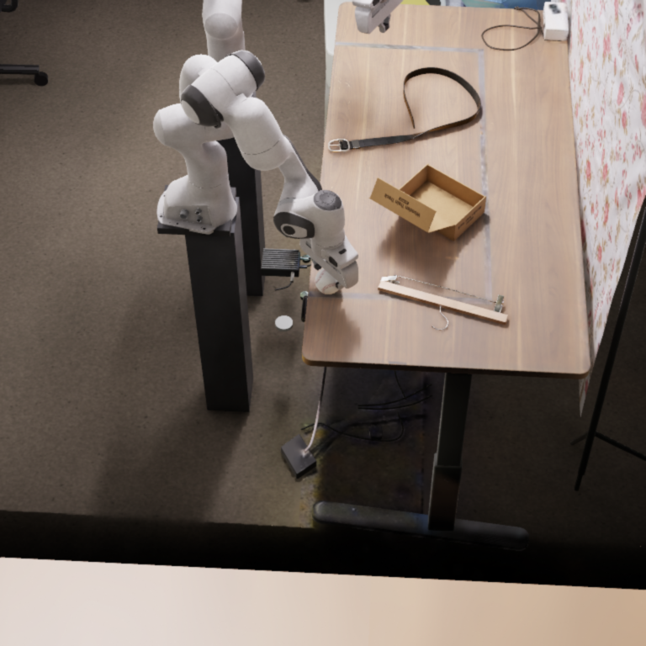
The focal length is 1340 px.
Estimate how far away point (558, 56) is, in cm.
421.9
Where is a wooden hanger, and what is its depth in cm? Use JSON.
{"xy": [390, 282], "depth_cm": 361.8}
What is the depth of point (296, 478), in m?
4.259
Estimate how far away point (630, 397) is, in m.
4.455
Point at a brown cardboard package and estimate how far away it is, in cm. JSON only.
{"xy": [431, 203], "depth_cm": 381.4}
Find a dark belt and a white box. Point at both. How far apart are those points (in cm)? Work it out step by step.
Dark belt: pixel (358, 145), depth: about 395.8 cm
White box: pixel (559, 10), depth: about 429.1 cm
Offset in the image plane: about 80.5 cm
Depth offset = 429.1 - 395.8 = 33.3 cm
Straight-line distance = sqrt(offset in the image plane^2 + depth offset^2) = sqrt(80.5^2 + 33.3^2) = 87.1 cm
